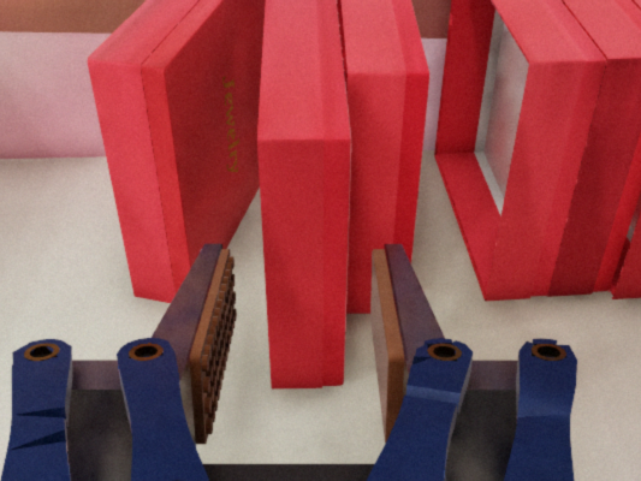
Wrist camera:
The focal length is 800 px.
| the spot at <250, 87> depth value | 29.1 cm. |
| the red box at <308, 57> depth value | 21.9 cm. |
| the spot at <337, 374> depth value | 24.2 cm. |
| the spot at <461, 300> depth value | 27.6 cm. |
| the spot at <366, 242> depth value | 25.0 cm. |
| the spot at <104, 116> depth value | 22.9 cm. |
